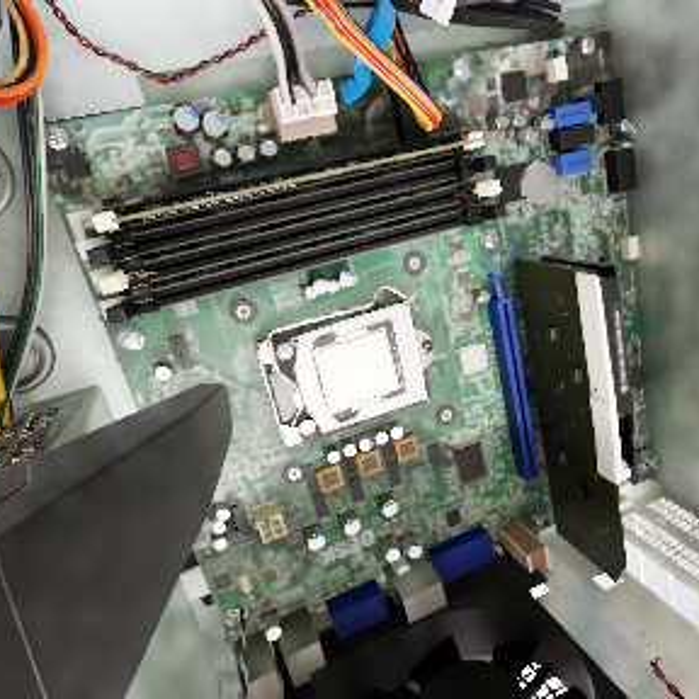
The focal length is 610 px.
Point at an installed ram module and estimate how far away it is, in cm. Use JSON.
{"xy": [192, 200], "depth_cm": 20.7}
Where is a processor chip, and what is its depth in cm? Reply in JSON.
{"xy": [345, 365], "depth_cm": 25.7}
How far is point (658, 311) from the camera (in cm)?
30.9
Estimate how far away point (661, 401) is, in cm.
33.0
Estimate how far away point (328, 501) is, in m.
0.28
